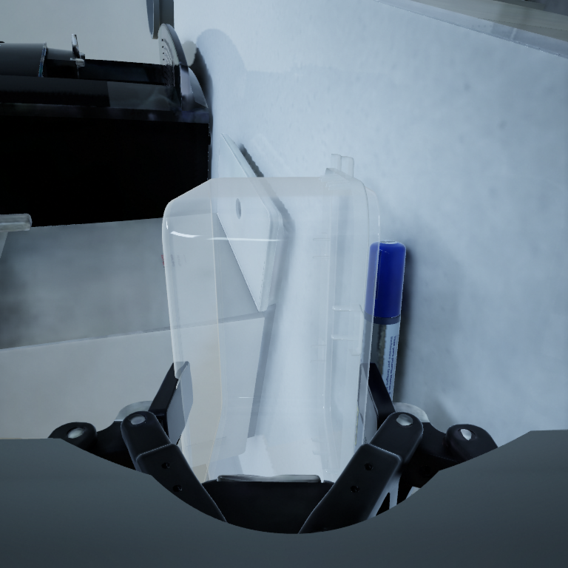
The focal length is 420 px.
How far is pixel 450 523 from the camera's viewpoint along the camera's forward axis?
0.61 inches

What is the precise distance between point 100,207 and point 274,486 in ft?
1.84

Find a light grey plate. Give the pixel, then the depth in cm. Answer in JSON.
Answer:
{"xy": [229, 166], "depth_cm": 41.6}

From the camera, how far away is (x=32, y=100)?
489 millimetres

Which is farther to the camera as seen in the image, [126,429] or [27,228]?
[27,228]

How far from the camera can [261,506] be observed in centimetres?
11.1

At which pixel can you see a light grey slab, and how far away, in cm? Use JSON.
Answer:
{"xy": [248, 167], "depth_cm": 37.6}

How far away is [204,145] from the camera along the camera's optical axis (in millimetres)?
583

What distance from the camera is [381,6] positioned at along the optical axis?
20.0cm

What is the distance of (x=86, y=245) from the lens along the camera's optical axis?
42.4 centimetres

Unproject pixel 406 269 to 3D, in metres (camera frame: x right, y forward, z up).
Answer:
(0.060, 0.204, 0.007)

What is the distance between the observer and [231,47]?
44.5 centimetres

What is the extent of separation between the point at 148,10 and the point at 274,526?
4.098 feet

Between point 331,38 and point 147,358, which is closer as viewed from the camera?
point 331,38

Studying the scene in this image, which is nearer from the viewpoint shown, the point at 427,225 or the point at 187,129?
the point at 427,225

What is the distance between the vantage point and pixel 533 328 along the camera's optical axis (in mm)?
142

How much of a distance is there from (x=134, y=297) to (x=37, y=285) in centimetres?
8.5

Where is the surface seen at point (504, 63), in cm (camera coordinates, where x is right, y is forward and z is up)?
(7.5, 14.2, 7.5)

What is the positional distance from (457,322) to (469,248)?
32mm
